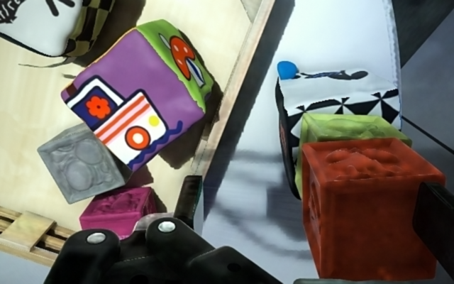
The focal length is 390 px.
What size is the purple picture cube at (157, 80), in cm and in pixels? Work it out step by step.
Physical size ≈ 10.1 cm
Opposite edges: (95, 135), (192, 50)
Size in pixels = sqrt((192 - 95)^2 + (135 - 50)^2) = 129 px
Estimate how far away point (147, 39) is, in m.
0.26
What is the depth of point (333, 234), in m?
0.18
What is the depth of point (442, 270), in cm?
73.5
